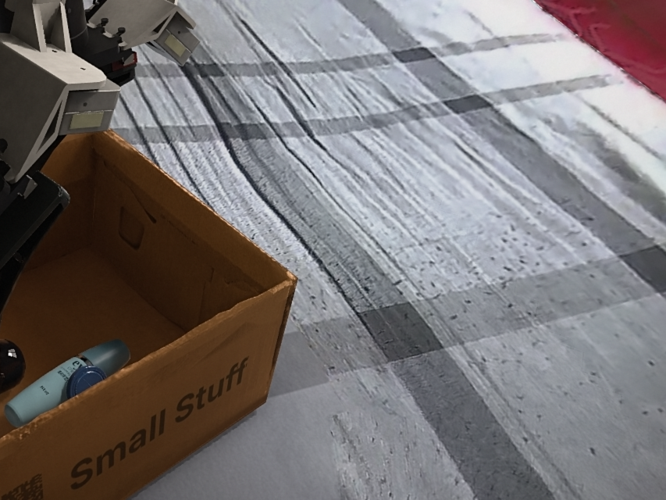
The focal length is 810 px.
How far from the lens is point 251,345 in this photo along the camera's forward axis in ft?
1.706

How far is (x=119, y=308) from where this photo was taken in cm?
61.9

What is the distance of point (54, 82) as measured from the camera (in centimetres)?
36.9

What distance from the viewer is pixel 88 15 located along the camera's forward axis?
0.569 meters

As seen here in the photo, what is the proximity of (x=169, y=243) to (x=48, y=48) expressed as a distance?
0.219m

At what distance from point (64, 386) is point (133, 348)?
0.073m

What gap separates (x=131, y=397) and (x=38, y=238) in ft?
0.349

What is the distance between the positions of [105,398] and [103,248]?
0.249 m

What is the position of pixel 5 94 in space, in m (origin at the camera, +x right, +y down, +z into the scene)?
(-0.152, -0.072, 0.378)

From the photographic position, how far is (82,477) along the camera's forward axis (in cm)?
45.4

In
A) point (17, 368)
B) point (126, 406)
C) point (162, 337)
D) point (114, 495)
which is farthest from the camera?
point (162, 337)

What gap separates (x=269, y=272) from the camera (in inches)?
20.88

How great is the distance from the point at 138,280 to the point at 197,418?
159mm

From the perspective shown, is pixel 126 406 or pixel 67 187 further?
pixel 67 187

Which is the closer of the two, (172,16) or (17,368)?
(17,368)

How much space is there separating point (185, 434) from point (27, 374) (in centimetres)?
12.4

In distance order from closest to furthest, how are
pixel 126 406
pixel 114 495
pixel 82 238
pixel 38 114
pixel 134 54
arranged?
pixel 38 114
pixel 126 406
pixel 114 495
pixel 134 54
pixel 82 238

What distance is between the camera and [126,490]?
499 mm

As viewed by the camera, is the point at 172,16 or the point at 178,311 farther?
the point at 178,311

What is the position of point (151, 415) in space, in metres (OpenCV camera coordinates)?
(-0.106, 0.096, 0.474)

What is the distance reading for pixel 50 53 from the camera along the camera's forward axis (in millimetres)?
393

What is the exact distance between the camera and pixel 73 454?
1.427 feet

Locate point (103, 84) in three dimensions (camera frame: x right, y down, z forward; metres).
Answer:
(-0.110, -0.079, 0.390)
